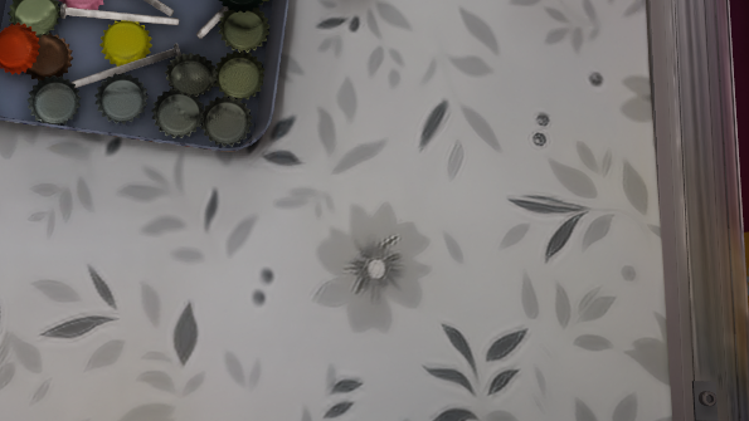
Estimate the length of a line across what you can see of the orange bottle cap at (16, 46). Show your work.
Actual size ≈ 3.0 cm
Edge pixels: (12, 23), (21, 71)
Apparent size = √((21 − 12)² + (71 − 23)²) = 49 px
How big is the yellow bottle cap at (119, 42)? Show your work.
Actual size ≈ 2.9 cm
Edge pixels: (103, 48), (148, 34)
Apparent size = √((148 − 103)² + (48 − 34)²) = 47 px
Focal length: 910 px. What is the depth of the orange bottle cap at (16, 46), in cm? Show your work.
Depth = focal length × actual size ÷ apparent size = 910 × 3.0 ÷ 49 = 55.7 cm
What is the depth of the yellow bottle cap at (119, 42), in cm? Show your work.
Depth = focal length × actual size ÷ apparent size = 910 × 2.9 ÷ 47 = 56.1 cm
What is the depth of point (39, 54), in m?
0.557
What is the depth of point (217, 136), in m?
0.558
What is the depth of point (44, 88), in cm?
55.8
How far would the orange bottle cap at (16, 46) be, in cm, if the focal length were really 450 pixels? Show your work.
Depth = focal length × actual size ÷ apparent size = 450 × 3.0 ÷ 49 = 27.6 cm
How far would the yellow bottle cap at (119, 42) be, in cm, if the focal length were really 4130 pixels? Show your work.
Depth = focal length × actual size ÷ apparent size = 4130 × 2.9 ÷ 47 = 254.8 cm
